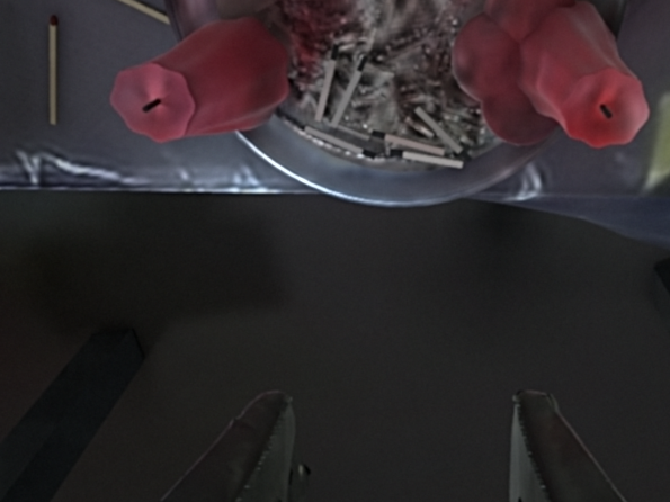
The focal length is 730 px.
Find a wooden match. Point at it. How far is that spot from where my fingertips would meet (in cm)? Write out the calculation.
Where the fingertips would meet: pixel (403, 424), depth: about 10.3 cm
Wooden match: pixel (54, 74), depth: about 28.8 cm
Forward = object depth - fingertip depth = 28.8 - 10.3 = 18.5 cm
Right of the fingertips: about -14.5 cm
Down from the fingertips: about -11.4 cm
Distance = sqrt(forward^2 + right^2 + down^2) = sqrt(18.5^2 + (-14.5)^2 + (-11.4)^2) = 26.1 cm
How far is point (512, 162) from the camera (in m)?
0.253
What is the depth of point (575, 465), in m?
0.080
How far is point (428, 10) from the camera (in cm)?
23.9
